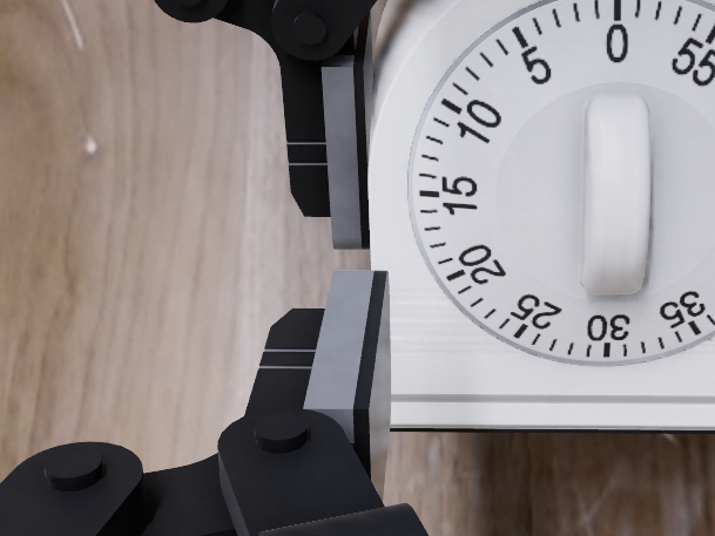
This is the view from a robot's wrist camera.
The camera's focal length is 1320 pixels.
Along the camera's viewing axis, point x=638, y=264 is 7.9 inches out.
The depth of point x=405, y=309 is 8.7 inches.
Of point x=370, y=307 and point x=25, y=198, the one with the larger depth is point x=25, y=198.
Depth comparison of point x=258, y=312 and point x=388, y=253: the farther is point x=258, y=312.
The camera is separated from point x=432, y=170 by 8.2 inches.
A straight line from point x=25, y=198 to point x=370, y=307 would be 9.7 inches long.
